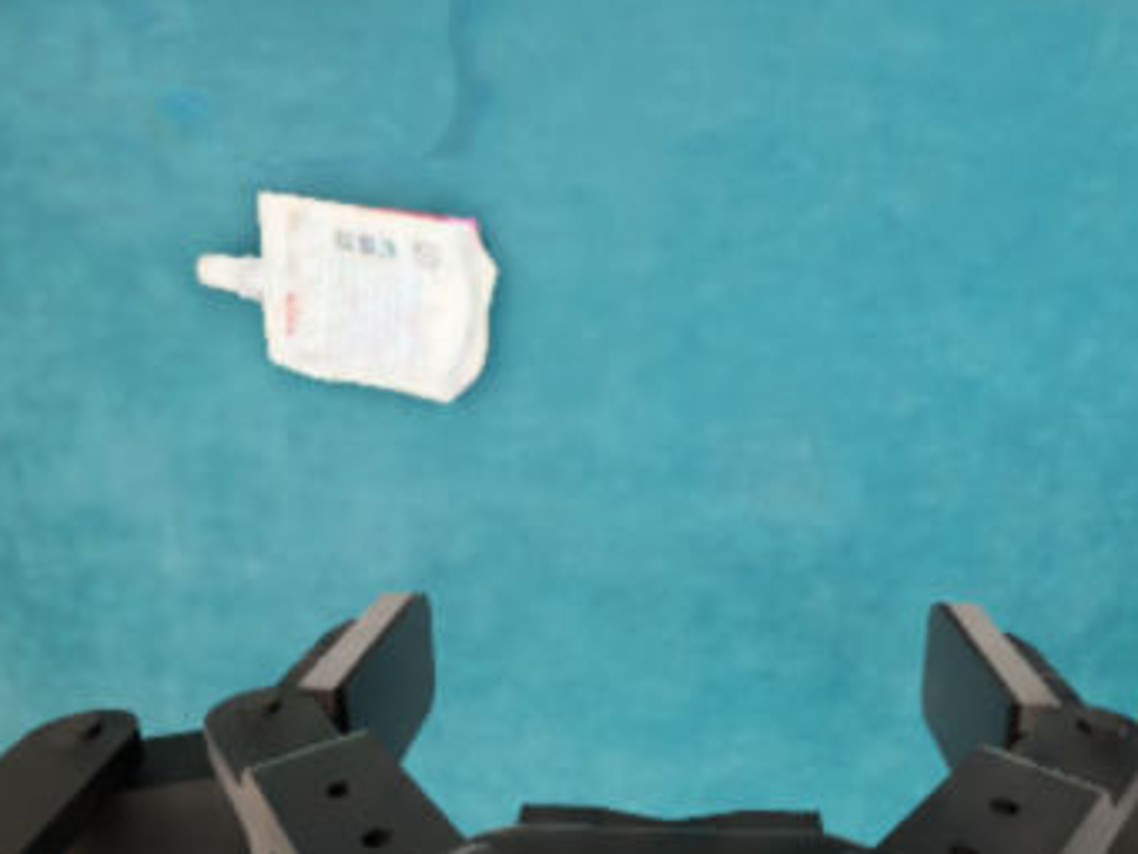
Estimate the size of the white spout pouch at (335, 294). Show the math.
Actual span ≈ 11.6 cm
Edge pixels: (238, 282), (488, 313)
Apparent span = sqrt((488 - 238)^2 + (313 - 282)^2) = 252 px
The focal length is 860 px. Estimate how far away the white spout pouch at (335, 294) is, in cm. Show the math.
Distance from the camera = focal length * actual span / apparent span = 860 * 11.6 / 252 = 39.6 cm
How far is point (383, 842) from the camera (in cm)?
7.6
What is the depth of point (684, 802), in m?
0.488
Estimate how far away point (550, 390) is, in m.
0.425
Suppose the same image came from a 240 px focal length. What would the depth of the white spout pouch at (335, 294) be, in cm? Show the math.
Distance from the camera = focal length * actual span / apparent span = 240 * 11.6 / 252 = 11.0 cm
